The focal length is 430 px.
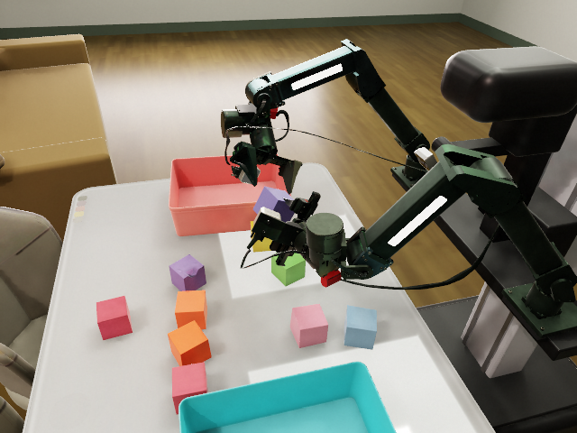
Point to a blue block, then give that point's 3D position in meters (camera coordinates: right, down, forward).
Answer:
(362,330), at (0.151, 0.231, 0.877)

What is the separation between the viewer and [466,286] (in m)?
2.093

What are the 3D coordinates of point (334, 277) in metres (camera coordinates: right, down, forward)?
(0.085, 0.112, 0.797)

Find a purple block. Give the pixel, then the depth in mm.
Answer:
[186,278], 978 mm

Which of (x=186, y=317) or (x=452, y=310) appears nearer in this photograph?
(x=186, y=317)

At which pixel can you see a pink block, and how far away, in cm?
(306, 335), 88.2 cm

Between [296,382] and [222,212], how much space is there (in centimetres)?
52.7

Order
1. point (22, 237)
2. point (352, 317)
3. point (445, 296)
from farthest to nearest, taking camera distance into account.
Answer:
point (445, 296) > point (22, 237) > point (352, 317)

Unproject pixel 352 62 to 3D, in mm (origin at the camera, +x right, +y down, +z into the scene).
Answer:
(146, -348, 980)

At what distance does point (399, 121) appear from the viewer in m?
1.107

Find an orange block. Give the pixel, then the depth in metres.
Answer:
(182,342), 0.837 metres

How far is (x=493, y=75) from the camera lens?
723 millimetres

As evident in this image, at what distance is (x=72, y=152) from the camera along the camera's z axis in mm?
1887

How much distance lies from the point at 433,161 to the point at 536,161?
0.841ft

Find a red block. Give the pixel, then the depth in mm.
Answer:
[108, 315], 885 mm

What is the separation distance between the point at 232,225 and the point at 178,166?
0.941 ft

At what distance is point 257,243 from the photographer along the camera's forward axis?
3.662 ft

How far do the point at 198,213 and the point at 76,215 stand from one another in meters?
0.386

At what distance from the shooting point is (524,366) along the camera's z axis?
1449 mm

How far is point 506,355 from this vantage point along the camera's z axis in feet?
4.403

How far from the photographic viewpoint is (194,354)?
84.0cm

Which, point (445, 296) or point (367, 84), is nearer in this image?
point (367, 84)
